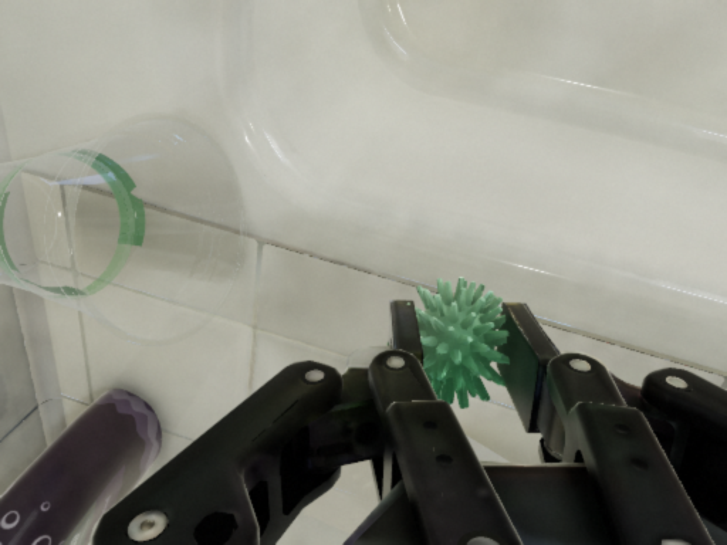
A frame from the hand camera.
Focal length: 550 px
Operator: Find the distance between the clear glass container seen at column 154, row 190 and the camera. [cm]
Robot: 26.5
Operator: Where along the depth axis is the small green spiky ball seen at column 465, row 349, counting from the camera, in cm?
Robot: 15.7
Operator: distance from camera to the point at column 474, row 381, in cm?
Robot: 16.2
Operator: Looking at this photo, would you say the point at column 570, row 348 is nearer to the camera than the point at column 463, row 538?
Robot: No.
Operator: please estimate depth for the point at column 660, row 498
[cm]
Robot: 8.0
